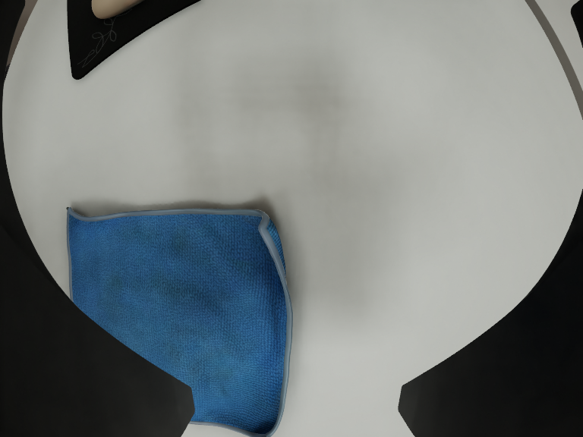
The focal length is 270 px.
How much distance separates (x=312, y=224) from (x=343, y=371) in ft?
0.33

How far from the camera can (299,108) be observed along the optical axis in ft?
0.55

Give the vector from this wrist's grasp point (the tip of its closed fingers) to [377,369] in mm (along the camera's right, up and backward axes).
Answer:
(56, -37, -79)

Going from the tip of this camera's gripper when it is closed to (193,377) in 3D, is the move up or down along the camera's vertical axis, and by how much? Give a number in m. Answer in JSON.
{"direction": "down", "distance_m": 0.039}

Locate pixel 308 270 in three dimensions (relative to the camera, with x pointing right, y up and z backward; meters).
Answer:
(0.010, -0.031, -0.162)

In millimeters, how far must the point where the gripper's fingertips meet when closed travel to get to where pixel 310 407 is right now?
102

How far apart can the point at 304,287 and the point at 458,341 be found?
12.2 centimetres

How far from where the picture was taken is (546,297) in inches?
1.14

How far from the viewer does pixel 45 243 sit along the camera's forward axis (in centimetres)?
16.5

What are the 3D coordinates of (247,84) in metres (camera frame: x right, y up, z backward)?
(-0.030, 0.092, -0.169)

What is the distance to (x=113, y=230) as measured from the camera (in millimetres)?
158

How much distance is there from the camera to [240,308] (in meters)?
0.16

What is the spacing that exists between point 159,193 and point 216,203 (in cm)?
4.2

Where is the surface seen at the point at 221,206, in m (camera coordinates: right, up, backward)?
(-0.044, 0.007, -0.165)

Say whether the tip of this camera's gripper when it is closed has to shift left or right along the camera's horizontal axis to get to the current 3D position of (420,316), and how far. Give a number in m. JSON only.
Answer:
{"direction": "right", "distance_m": 0.084}

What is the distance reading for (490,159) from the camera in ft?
0.54

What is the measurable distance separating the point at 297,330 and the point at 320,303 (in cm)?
2.3

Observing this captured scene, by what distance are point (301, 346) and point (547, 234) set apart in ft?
0.74

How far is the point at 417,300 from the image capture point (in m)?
0.16

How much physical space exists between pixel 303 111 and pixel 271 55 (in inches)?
2.06

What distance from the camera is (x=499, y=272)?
159 mm

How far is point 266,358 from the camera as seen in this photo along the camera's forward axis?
155 mm
